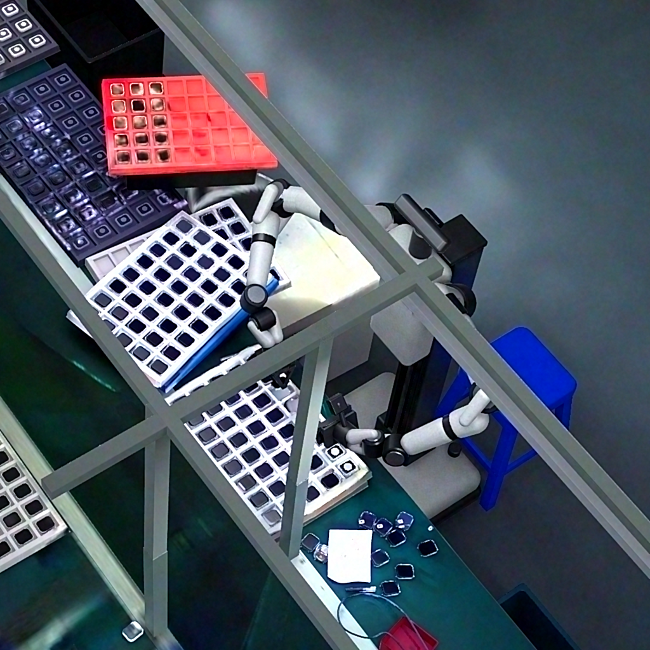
how far away is the white tray seen at (198, 313) from the camera in this shot
(in feet) A rough figure will do.
Answer: 15
How far is the white tray seen at (198, 313) from the point at (232, 73)? (in feet) A rough figure will do.
Answer: 3
does the point at (441, 506) exceed 8 ft in distance from the camera
Write 1 for yes and 0 for no.
Answer: 1
